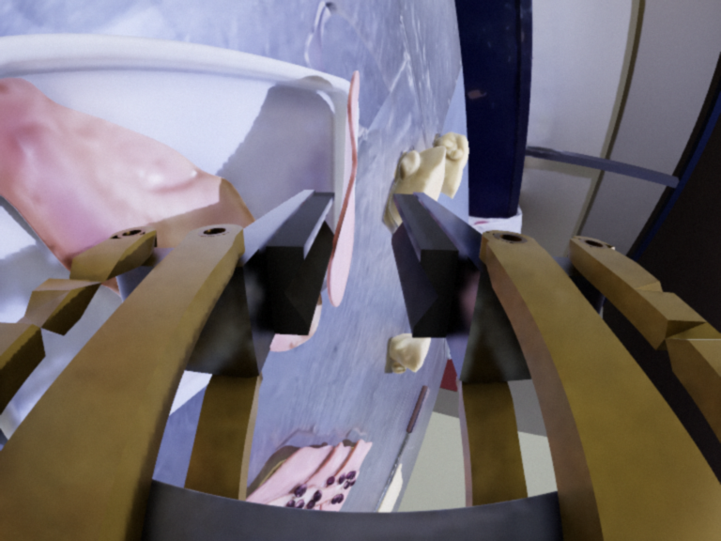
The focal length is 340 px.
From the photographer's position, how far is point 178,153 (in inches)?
4.02

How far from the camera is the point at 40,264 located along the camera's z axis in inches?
2.56

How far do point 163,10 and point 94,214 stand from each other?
77 mm

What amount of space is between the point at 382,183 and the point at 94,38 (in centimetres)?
26.8

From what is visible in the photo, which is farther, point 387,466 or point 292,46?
point 387,466

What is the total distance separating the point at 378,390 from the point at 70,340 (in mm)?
388

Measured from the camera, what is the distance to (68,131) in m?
0.061

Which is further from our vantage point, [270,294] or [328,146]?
[328,146]

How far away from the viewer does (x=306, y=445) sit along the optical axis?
25.3 cm

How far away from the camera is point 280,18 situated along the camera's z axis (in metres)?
0.136

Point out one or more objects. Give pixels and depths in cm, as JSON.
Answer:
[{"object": "ham slice", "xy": [344, 210], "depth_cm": 11.7}, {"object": "knife", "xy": [415, 419], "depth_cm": 72.1}]

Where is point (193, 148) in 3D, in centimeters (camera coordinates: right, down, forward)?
(-6.3, -4.6, 11.1)

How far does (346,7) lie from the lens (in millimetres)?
186

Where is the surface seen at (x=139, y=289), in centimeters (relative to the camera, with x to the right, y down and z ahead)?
(-2.4, 0.2, 3.2)

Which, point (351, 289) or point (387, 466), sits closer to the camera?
point (351, 289)

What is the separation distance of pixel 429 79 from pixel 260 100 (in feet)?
1.129

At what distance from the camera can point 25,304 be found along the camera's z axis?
61mm

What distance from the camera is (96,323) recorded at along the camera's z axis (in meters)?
0.085
